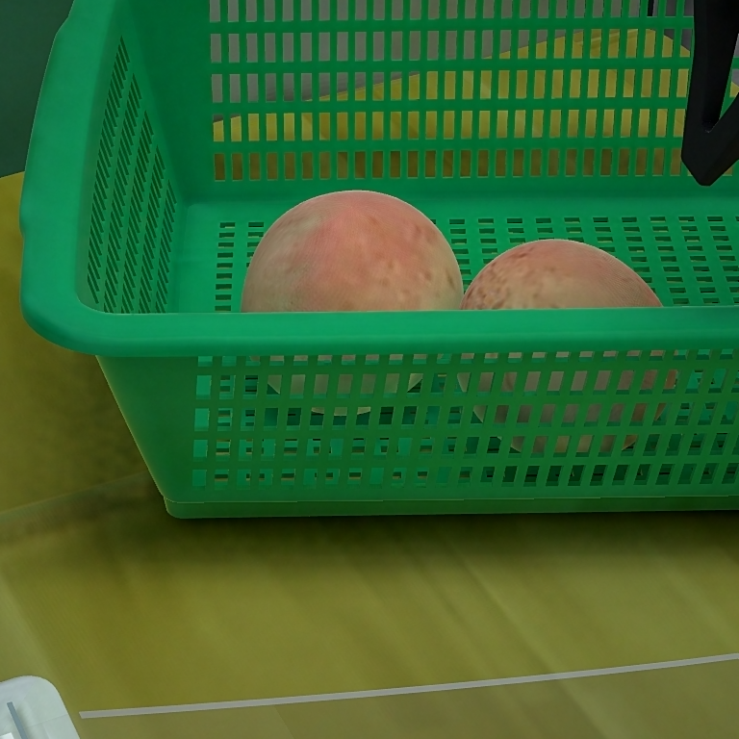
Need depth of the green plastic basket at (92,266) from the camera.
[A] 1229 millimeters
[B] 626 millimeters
[B]
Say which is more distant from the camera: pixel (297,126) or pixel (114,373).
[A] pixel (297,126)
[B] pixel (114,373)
[A]
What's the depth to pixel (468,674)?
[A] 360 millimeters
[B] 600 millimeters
[B]
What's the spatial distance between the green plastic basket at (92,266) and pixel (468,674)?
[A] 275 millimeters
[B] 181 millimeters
[B]
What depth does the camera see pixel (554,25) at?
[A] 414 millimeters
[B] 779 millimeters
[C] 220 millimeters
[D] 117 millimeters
[B]
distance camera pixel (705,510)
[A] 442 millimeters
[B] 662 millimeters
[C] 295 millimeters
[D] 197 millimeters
[B]
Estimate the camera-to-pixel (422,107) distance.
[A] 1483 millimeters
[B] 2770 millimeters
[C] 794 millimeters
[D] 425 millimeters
[C]
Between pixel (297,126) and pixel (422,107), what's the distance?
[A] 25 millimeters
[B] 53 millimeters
[B]
